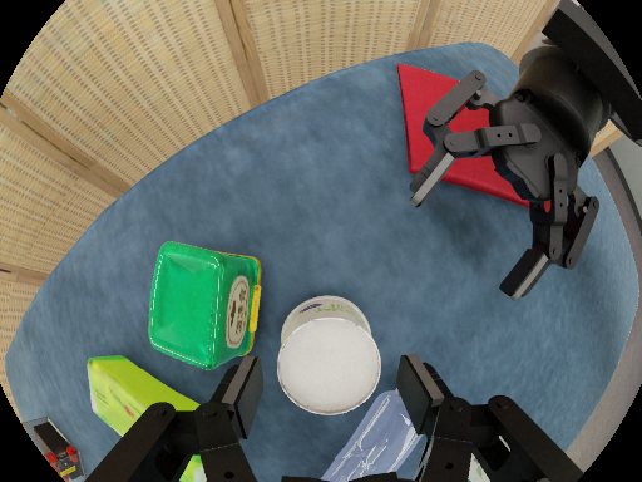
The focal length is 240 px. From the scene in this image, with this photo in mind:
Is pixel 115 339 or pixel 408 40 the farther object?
pixel 408 40

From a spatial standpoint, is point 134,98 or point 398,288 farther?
point 134,98

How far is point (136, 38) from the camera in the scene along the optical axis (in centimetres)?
24.9

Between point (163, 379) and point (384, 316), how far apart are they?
0.235m

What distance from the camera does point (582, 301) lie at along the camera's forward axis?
0.199 m

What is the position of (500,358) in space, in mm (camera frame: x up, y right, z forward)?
(-128, 196, 191)

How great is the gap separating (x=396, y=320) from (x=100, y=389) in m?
0.309

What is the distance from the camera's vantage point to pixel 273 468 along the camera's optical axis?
0.545ft

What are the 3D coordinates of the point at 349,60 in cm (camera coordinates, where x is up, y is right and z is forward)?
(47.3, 7.4, 51.1)

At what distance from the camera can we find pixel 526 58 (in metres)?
0.100

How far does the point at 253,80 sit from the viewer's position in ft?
1.776

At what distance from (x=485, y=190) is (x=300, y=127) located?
8.75 inches

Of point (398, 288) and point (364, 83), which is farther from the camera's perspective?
point (364, 83)

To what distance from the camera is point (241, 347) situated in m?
0.177

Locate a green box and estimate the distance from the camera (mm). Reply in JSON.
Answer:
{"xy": [187, 306], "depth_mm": 139}

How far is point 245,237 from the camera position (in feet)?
0.726

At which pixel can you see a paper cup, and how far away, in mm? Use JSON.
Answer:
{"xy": [317, 355], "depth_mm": 113}

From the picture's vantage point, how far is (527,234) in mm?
223

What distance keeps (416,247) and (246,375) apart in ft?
0.613
